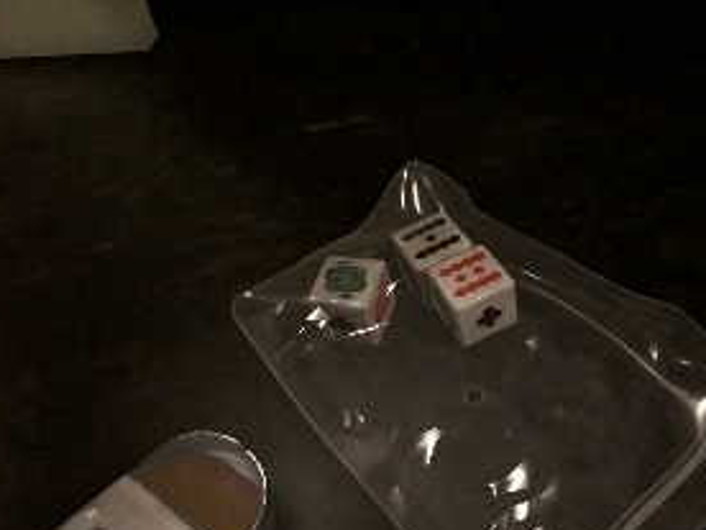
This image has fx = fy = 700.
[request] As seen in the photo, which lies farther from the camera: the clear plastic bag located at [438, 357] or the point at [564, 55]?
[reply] The point at [564, 55]
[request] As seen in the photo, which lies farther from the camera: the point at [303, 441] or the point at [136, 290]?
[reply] The point at [136, 290]
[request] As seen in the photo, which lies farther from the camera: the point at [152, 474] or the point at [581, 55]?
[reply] The point at [581, 55]
